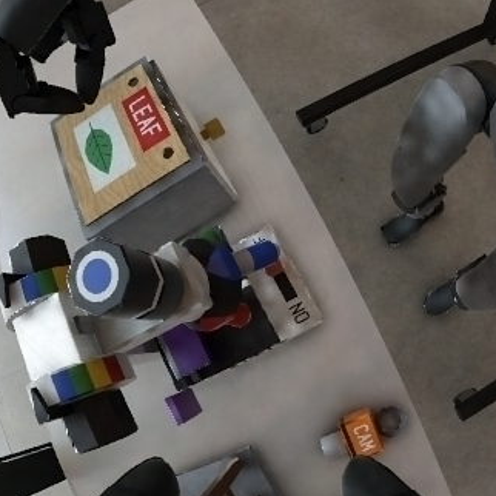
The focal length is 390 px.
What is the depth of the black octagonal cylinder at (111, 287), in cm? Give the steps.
Physical size ≈ 2.9 cm
Opposite edges: (102, 317), (126, 246)
Apparent size = sqrt((126 - 102)^2 + (317 - 246)^2) = 75 px
Distance = focal length * physical size / apparent size = 390 * 2.9 / 75 = 15.1 cm
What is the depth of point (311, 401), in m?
0.342
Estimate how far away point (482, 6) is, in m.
1.171
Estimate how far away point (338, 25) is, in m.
1.288
